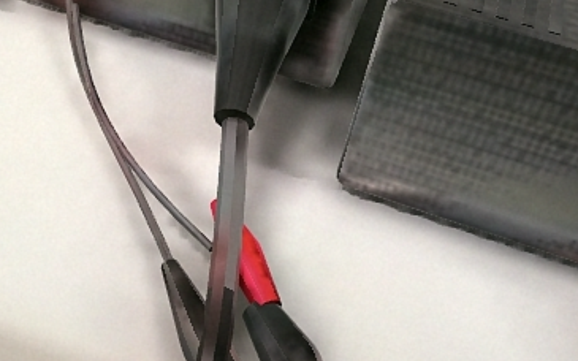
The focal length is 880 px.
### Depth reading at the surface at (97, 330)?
Approx. 18.2 cm

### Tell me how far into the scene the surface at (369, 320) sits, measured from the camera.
Approx. 19.7 cm

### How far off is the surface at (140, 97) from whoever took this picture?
Approx. 23.6 cm

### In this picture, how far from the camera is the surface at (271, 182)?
Approx. 22.1 cm

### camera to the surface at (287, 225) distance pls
Approx. 21.2 cm

